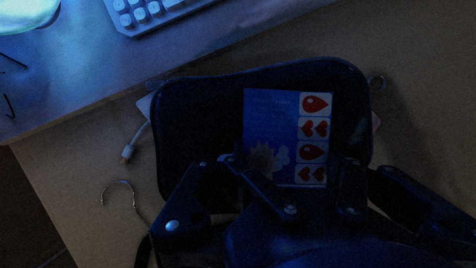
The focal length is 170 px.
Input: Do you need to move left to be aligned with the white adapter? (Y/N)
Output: Y
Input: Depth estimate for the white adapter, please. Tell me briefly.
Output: Roughly 22.6 cm.
